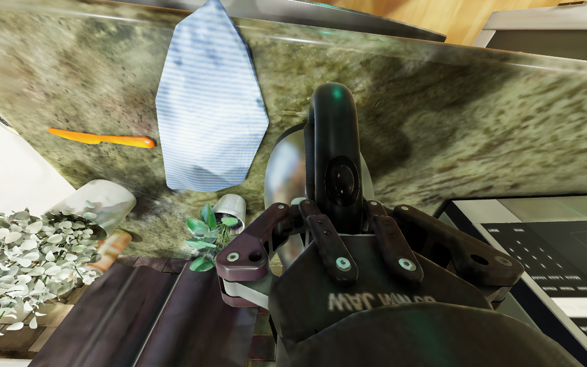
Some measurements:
Give the along-axis distance from the fingertip plane to the light blue cloth at (192, 93). I need it in cm.
=> 11.4 cm.
Give the along-axis distance from the fingertip plane to the bushy potted plant at (92, 204). I need it in cm.
=> 11.7 cm.
Give the along-axis distance from the fingertip plane to the small green potted plant at (223, 224). I need it in cm.
=> 13.6 cm.
What's the vertical misalignment between the gripper heading and the light blue cloth at (192, 93), seen in the wrist cam? I need it in cm.
=> Up by 9.4 cm.
Tell me whether the small green potted plant at (223, 224) sits left of the fingers.
=> Yes.
